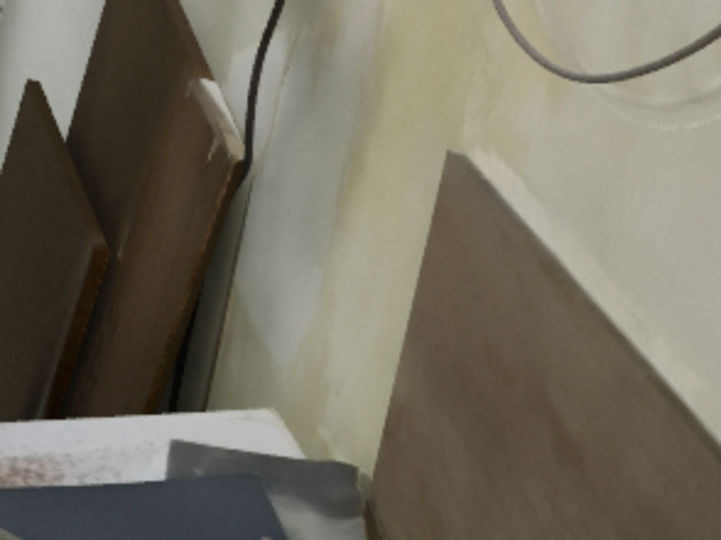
Input: Where along the depth axis is the point at <310, 450>, counting from the camera? Roughly is fine.
Output: 126 centimeters
Input: Who's farther from the camera here, the point at <572, 150> or the point at <364, 484>?
Output: the point at <364, 484>
Input: How much distance separates the camera from the dark sandpaper at pixel <302, 492>? Roughly is fine.
Output: 112 centimeters
Input: Which of these two is further from the camera: the point at <540, 170>, the point at <91, 173>?
Output: the point at <91, 173>
Input: Find the distance between the point at <91, 173> and the dark sandpaper at pixel <302, 492>. Roughly is fine.
Output: 69 centimeters
